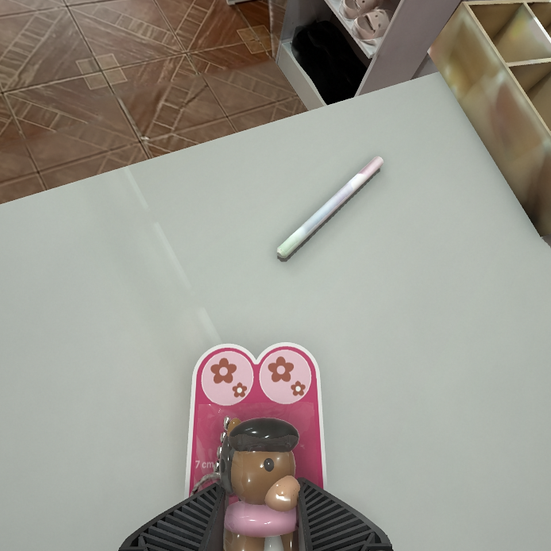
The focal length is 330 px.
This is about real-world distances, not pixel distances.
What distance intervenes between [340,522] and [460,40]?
38.9 centimetres

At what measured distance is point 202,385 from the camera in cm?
15.8

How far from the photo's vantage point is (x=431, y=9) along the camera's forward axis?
3.539ft

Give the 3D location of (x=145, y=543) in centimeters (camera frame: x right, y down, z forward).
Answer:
(-3.9, 8.1, 9.8)

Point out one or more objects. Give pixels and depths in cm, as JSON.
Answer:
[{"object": "pastel pen", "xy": [342, 198], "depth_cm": 25.2}]

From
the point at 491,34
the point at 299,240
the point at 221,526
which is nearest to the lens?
the point at 221,526

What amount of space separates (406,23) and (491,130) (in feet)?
3.432

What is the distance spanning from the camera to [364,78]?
4.052 feet

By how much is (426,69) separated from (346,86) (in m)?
0.319

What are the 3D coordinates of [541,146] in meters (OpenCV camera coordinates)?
(0.217, -0.105, 0.270)

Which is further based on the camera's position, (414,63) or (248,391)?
(414,63)

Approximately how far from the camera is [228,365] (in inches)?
6.37

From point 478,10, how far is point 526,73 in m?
0.073

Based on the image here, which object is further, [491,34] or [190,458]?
[491,34]

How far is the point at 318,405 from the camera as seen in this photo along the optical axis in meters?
0.155

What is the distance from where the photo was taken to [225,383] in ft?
0.520

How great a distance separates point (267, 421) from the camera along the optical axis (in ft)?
0.438

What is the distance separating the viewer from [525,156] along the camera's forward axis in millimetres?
283
